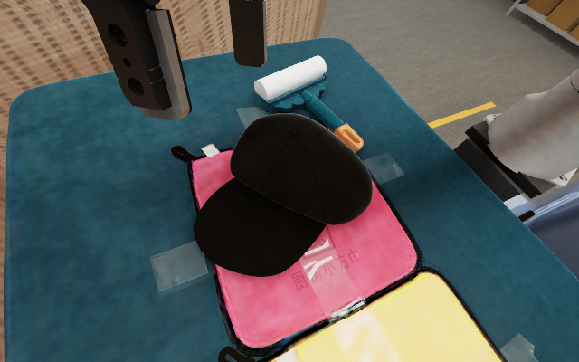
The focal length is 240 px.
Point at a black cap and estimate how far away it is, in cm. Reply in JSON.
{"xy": [269, 234], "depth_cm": 32.1}
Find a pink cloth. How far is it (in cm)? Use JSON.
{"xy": [341, 265], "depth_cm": 33.2}
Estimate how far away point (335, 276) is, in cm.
32.4
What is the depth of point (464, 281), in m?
0.348
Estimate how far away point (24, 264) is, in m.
0.284
